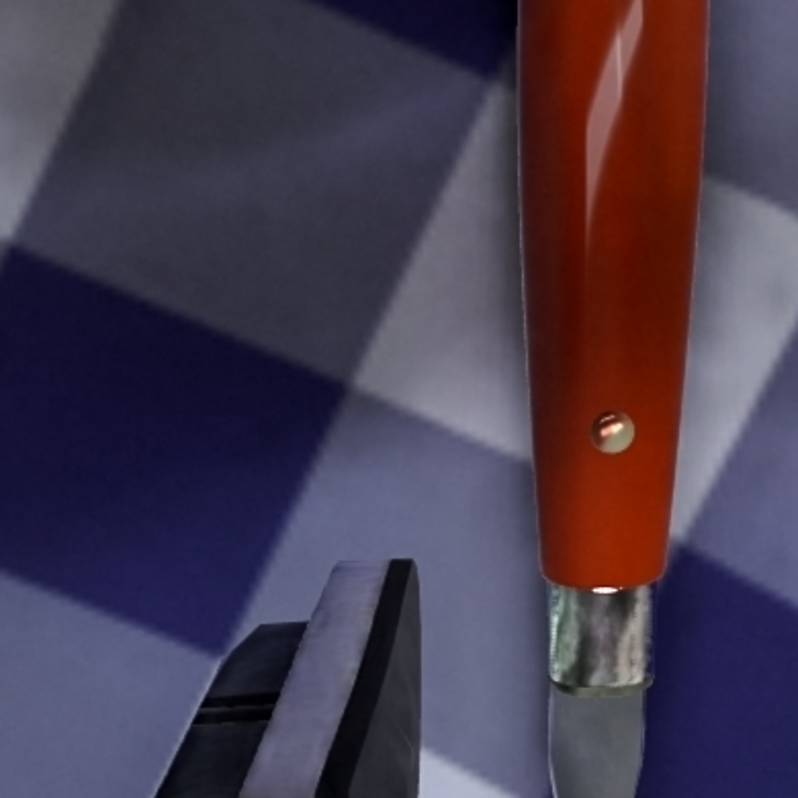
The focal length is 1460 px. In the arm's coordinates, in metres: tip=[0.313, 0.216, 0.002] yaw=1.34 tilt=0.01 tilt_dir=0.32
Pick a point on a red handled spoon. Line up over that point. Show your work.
Red handled spoon: pixel (631, 64)
Where the gripper would land: (634, 472)
Gap right in the image ≈ -0.002 m
Gap up in the image ≈ 0.046 m
Image right, in the arm's axes = (cos(yaw), sin(yaw)) = (cos(1.34), sin(1.34)) = (0.229, 0.973)
Image up, in the arm's axes = (-sin(yaw), cos(yaw)) = (-0.973, 0.229)
Move = gap right · image right + gap up · image up = -0.002 · (0.229, 0.973) + 0.046 · (-0.973, 0.229) = (-0.045, 0.009) m
Goal = tip + move = (0.313, 0.216) + (-0.045, 0.009) = (0.268, 0.225) m
Length of the move = √((-0.045)² + 0.009²) = 0.046 m
Lined up already (within 0.02 m)? 0.046 ≥ 0.02, so no
